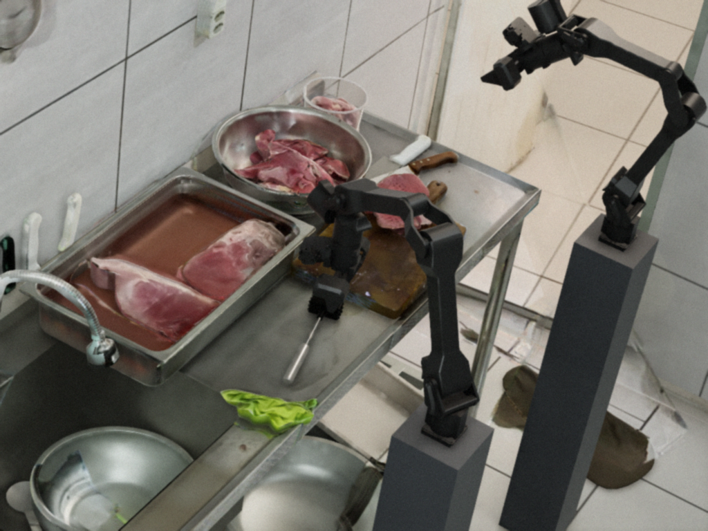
Measure the straight-line distance from the white handled knife at 28,254 to the meat joint at 170,316. Give it in feet. Digits only. 0.9
From where the camera is, is the black handled knife at 5,245 the more distant one compared to pixel 682,274? Write 1 for yes and 0 for no. 0
Which one is less deep in the scene, pixel 302,6 or the meat joint at 170,316? meat joint at 170,316
Give me the depth of pixel 26,36. Give it in feet. Digits only. 9.3
Measure the straight-line distance from pixel 102,422 to the black handled knife at 5,245. Give it in feet. Digits only. 1.4
Does the white handled knife at 28,254 sit beyond the 21ft mark from the camera? Write 1 for yes and 0 for no. 0
What's the spatial distance between pixel 228,273 and pixel 682,274, in feet? Digits only. 5.1
